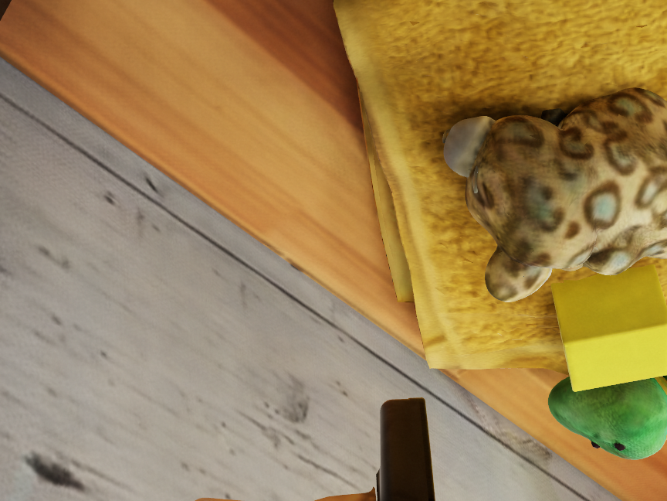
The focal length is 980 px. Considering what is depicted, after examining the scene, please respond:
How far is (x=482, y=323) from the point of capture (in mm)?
294

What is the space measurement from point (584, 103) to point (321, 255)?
0.10 m

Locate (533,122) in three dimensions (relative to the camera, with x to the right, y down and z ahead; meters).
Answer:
(0.048, -0.031, 0.234)

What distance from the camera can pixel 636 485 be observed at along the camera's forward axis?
388mm

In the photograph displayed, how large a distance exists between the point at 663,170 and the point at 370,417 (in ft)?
0.39

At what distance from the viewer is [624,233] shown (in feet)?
0.77

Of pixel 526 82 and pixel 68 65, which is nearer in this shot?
pixel 526 82

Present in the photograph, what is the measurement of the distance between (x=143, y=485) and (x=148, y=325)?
0.04 metres

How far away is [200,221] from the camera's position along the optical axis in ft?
0.94

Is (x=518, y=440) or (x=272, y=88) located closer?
(x=272, y=88)

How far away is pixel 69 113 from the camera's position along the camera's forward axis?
270mm

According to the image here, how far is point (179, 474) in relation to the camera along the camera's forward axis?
22.9cm

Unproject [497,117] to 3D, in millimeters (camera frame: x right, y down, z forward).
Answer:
(41, -33, 246)

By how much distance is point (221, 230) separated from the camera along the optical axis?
0.29 metres

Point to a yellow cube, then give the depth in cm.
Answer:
(589, 314), 26.6 cm

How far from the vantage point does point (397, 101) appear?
0.809 feet

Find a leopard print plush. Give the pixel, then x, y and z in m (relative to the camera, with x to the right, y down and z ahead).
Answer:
(556,185), at (0.052, -0.015, 0.224)

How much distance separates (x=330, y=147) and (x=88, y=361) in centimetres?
9.4

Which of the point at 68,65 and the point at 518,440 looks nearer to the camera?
the point at 68,65
